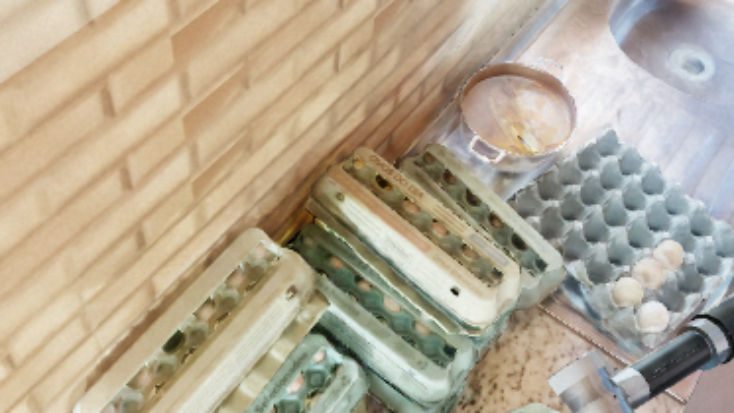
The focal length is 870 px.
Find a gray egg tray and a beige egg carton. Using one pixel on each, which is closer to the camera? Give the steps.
Gray egg tray: pixel (577, 195), depth ≈ 136.5 cm
Beige egg carton: pixel (429, 274), depth ≈ 107.5 cm
Comparison: 107.5 < 136.5
Closer: beige egg carton
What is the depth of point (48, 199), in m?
0.692
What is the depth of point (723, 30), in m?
1.897
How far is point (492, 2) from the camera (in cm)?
144.2
